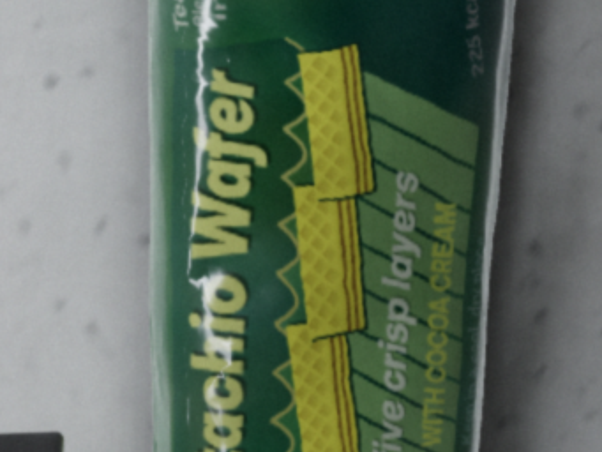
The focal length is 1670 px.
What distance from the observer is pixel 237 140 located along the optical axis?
0.194m

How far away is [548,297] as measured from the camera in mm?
230

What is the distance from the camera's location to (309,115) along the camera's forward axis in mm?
193

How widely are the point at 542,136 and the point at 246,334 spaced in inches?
1.98

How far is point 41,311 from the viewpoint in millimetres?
223

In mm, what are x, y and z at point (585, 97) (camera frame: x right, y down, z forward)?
(36, -16, 223)

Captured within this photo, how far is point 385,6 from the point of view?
0.192 m

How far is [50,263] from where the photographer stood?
8.71 inches

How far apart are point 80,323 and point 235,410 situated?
32 mm

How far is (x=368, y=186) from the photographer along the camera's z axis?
19.5cm

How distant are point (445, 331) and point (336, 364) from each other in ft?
0.045

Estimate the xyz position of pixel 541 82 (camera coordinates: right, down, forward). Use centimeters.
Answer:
(3.0, -1.8, 22.1)

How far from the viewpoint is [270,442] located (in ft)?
0.665
